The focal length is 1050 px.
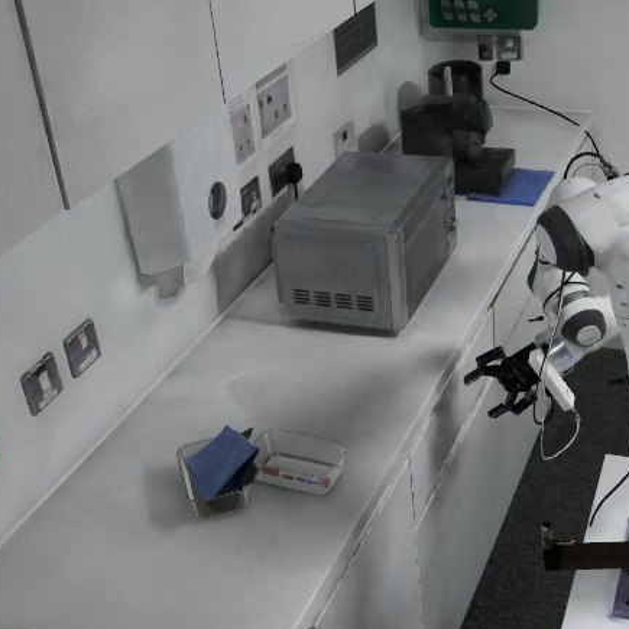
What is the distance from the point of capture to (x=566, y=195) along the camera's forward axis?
5.498 ft

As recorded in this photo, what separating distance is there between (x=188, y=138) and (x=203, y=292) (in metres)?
0.479

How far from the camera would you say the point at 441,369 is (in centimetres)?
217.9

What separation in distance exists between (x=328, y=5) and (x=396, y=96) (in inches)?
48.64

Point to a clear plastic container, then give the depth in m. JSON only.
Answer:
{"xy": [307, 459], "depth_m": 1.960}

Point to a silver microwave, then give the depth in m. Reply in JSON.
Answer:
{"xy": [366, 226], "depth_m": 2.218}

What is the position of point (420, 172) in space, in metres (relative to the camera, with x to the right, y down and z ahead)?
(0.248, -0.333, 2.446)

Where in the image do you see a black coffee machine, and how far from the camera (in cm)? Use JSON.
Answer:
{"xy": [444, 126], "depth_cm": 287.3}

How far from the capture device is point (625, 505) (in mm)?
1970

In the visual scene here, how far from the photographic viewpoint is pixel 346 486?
1.885 m

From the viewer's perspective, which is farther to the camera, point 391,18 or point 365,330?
point 391,18

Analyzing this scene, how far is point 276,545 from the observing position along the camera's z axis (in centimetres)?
177.2

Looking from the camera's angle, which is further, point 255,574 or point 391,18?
point 391,18

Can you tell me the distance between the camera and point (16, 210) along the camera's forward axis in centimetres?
137.4

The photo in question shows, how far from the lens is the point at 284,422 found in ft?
6.810

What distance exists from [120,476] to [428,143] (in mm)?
1392

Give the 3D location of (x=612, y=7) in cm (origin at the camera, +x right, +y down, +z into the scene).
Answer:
(93.4, -96.2, 322.0)

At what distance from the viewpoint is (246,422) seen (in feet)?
6.857

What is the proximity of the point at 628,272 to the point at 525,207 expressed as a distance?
133.0 centimetres
